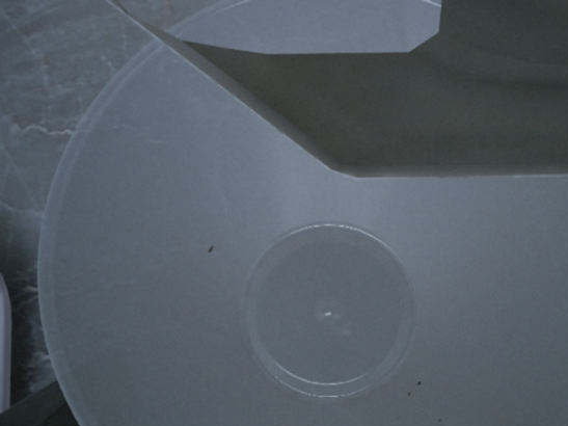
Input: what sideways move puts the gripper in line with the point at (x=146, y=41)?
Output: 6.7cm to the left.
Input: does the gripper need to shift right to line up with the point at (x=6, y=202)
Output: No.
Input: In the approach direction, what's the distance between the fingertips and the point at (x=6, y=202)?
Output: Approximately 7.4cm.
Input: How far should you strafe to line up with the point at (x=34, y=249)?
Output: 9.6cm to the left.
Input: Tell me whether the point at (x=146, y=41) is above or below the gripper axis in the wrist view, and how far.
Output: 4.4cm up.
